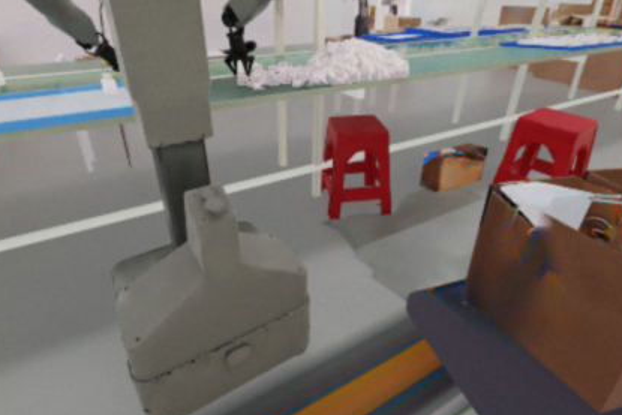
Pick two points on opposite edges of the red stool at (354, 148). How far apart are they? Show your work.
Actual size ≈ 43.9 cm
Opposite edges: (353, 115), (356, 200)
Size in the image = √((356 − 353)² + (200 − 115)²) = 85 px
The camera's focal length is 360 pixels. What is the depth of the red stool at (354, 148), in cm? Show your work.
Distance from the camera = focal length × actual size / size in the image = 360 × 43.9 / 85 = 185.9 cm
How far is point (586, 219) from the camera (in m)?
1.052
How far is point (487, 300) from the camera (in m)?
1.091
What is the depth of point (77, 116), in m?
1.001
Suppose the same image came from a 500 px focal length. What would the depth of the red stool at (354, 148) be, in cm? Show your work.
Distance from the camera = focal length × actual size / size in the image = 500 × 43.9 / 85 = 258.2 cm
